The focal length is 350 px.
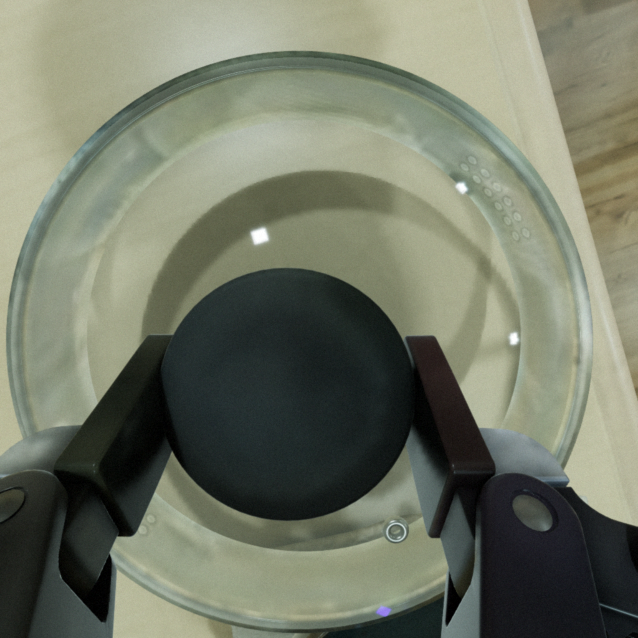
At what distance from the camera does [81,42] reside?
0.17 metres

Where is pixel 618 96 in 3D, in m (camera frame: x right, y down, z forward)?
(0.767, -0.569, 0.887)

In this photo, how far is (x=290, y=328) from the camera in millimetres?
70

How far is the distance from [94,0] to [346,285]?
0.697 feet

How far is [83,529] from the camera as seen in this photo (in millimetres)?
52

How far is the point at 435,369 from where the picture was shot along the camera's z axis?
71 mm

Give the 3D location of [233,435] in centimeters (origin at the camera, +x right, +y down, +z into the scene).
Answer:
(-1.8, 2.4, 7.2)

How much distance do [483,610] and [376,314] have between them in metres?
0.05

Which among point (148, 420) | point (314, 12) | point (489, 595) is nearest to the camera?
point (489, 595)

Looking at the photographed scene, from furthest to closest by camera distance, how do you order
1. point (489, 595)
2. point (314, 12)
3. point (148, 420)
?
point (314, 12) > point (148, 420) > point (489, 595)

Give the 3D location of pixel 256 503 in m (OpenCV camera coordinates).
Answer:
(-0.013, 0.039, 0.074)

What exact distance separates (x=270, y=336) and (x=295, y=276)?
13mm

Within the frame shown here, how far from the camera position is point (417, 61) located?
17.0 centimetres

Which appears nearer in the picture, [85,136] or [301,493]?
[301,493]

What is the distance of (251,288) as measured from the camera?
0.07 meters

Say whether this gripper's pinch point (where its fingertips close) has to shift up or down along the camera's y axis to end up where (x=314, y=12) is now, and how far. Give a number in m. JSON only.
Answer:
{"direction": "up", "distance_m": 0.159}

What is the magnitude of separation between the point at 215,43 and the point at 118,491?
200 millimetres

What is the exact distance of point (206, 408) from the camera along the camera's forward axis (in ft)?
0.23

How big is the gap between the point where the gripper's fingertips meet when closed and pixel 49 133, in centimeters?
18.7

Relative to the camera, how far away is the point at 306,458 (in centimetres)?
7.2

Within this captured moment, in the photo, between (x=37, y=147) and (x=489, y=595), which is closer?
(x=489, y=595)

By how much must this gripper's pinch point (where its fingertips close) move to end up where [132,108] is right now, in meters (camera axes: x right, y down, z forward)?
(-0.055, -0.080, 0.022)

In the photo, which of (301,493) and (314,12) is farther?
(314,12)

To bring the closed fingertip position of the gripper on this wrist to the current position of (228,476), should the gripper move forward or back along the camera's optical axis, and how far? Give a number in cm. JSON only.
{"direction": "back", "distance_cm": 1.9}

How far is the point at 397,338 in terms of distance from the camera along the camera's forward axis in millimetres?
72

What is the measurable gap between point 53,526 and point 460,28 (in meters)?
0.23

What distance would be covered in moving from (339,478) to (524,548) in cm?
3.9
